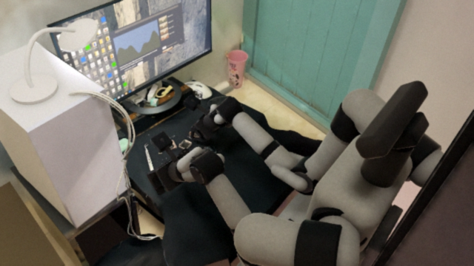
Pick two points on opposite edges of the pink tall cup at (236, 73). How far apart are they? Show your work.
True span ≈ 18.7 cm
Opposite edges: (236, 50), (236, 88)
Apparent span = 88 − 50 = 38 px
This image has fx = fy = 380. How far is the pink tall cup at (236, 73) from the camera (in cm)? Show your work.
Distance = focal length × true span ÷ apparent span = 380 × 18.7 ÷ 38 = 187.0 cm
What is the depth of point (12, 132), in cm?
79.0
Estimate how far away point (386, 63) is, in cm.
134.7
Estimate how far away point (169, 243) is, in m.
1.050
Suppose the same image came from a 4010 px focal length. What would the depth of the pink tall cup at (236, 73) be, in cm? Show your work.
Distance = focal length × true span ÷ apparent span = 4010 × 18.7 ÷ 38 = 1973.3 cm
